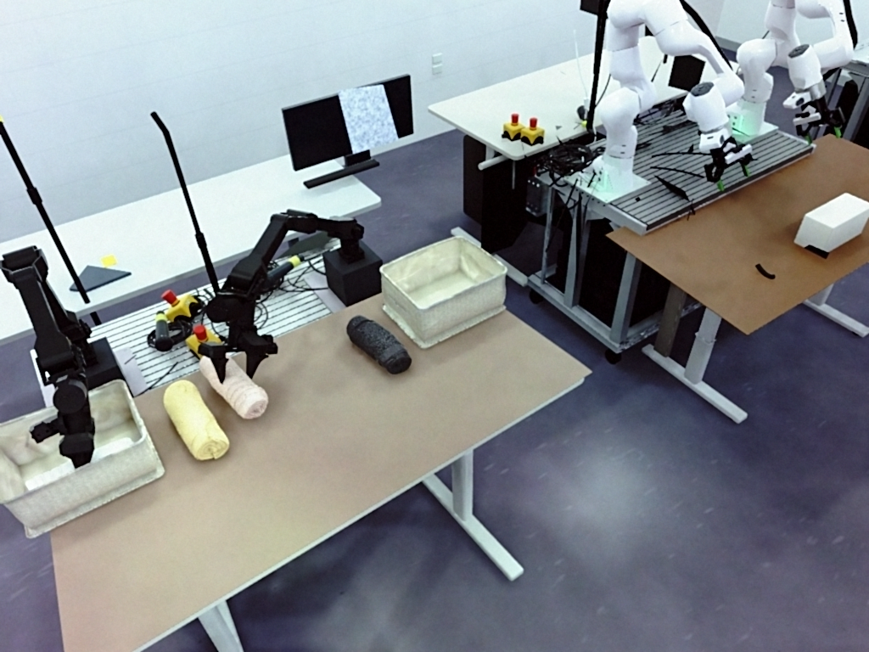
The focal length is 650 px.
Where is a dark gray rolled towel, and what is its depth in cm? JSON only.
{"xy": [381, 343], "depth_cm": 163.9}
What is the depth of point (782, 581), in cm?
213.9
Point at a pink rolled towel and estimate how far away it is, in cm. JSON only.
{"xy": [252, 398], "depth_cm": 148.8}
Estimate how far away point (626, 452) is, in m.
2.55
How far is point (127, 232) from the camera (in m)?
2.48
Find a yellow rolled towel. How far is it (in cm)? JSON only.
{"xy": [177, 406], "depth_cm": 149.4}
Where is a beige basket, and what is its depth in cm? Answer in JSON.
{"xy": [447, 305], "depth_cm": 167.3}
